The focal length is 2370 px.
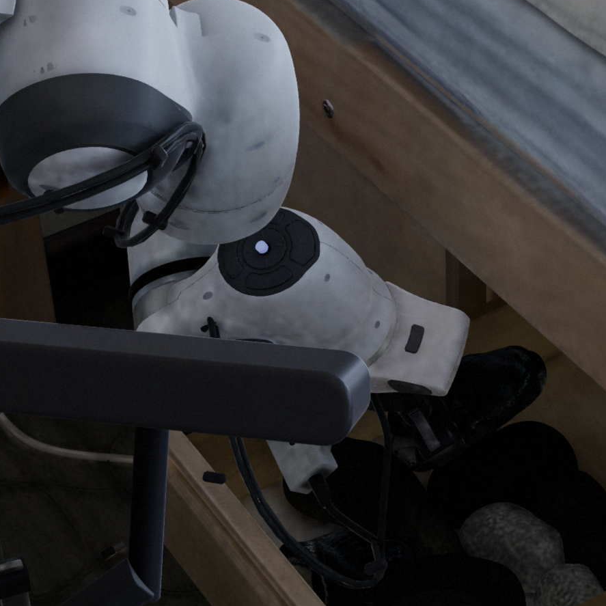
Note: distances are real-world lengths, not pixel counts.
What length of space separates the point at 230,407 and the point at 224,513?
34.82 inches

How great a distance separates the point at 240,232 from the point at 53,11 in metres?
0.241

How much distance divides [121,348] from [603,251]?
0.710 meters

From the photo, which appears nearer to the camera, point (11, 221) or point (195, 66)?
point (11, 221)

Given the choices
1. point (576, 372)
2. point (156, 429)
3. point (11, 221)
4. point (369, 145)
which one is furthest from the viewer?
point (576, 372)

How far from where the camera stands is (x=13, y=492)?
2752 mm

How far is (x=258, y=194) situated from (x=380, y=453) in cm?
48.1

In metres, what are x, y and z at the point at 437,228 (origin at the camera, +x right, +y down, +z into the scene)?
(0.100, -0.055, 1.762)

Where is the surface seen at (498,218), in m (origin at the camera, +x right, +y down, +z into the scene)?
(0.138, -0.059, 1.674)

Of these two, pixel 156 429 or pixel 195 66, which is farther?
pixel 195 66

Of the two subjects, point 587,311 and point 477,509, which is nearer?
point 587,311

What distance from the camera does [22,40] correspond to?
1.323 metres

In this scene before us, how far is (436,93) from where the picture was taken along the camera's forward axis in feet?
5.670

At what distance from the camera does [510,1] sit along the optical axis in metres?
1.581

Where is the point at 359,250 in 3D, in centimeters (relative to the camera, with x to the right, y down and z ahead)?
(5.2, -4.9, 218.5)

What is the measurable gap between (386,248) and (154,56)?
32.08 inches

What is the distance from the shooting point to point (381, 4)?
5.657 ft

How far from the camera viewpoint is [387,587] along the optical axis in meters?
1.804

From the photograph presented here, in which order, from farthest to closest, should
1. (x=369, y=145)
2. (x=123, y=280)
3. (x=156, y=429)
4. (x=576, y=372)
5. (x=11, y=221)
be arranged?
(x=123, y=280), (x=576, y=372), (x=369, y=145), (x=11, y=221), (x=156, y=429)

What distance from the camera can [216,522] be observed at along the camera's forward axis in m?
1.837

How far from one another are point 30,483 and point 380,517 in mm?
1105

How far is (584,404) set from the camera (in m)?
2.022

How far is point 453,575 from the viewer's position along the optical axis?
1790 mm
